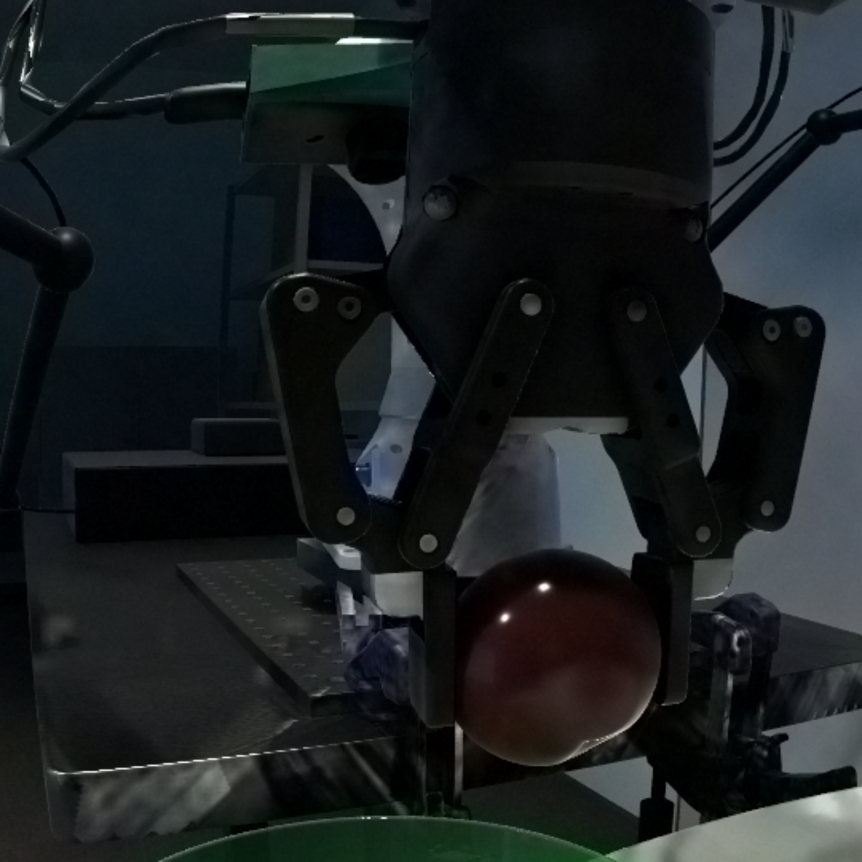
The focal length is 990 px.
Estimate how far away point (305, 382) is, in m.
0.20
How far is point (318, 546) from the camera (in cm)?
76.9
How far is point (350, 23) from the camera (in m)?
0.20
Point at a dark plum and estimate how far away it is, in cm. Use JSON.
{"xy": [527, 644], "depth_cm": 22.0}
